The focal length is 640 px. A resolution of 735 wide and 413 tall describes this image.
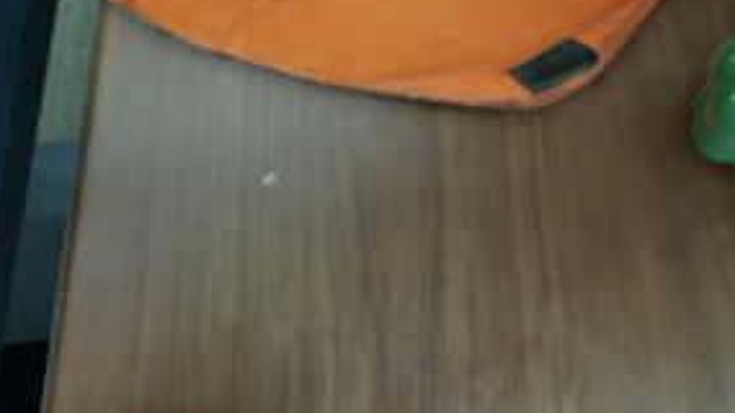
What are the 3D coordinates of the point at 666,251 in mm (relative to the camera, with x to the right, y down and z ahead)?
(125, 20, 253)

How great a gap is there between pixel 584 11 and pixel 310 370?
0.633 ft

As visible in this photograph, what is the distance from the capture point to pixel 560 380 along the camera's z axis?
252 millimetres

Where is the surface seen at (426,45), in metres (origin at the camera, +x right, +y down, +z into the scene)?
(0.028, -0.074, 0.291)

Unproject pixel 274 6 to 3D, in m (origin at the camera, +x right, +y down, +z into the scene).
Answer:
(-0.039, -0.092, 0.307)

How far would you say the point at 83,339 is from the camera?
11.39 inches

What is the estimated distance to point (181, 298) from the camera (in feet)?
0.939

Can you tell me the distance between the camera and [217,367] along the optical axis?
278 mm

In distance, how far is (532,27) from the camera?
28.4cm

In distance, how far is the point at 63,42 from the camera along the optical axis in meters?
1.230

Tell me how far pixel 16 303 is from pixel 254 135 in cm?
77.9

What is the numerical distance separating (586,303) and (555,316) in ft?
0.045

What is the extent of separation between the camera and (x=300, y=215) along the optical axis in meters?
0.285

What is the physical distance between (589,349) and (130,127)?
213 millimetres

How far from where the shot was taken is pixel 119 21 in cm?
32.1

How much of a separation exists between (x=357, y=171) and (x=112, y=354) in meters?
0.111

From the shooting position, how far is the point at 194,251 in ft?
0.950
